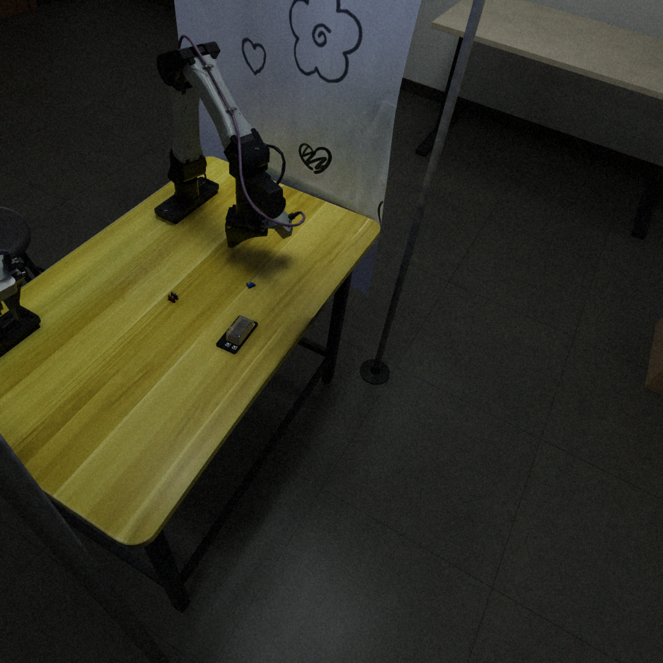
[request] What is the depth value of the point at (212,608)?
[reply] 4.8 feet
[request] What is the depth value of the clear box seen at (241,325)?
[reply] 3.8 feet
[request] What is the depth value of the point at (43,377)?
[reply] 3.5 feet
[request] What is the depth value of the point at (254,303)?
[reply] 4.1 feet
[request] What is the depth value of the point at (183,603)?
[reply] 4.6 feet
